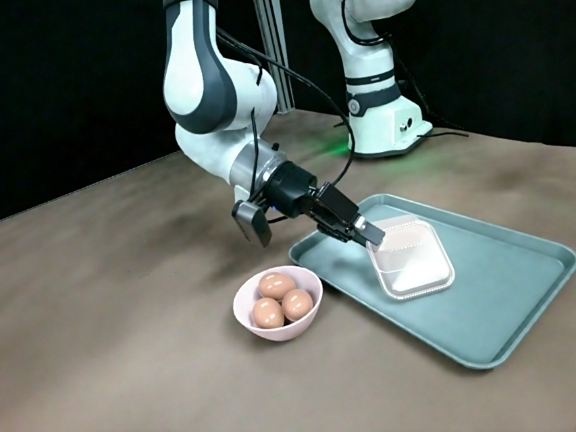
From where the picture was taken, the egg box lid at pixel [419, 266] is about 48.1 cm away.
For pixel [172, 326] versus pixel [488, 312], closer to the camera is pixel [488, 312].
Pixel [552, 277] appears at a camera distance of 46.0 cm.
The segment joining pixel [442, 426] and the egg box lid at pixel [419, 266] has a length of 19.4 cm.
The range from the camera to pixel [389, 26] is 99.2 cm.
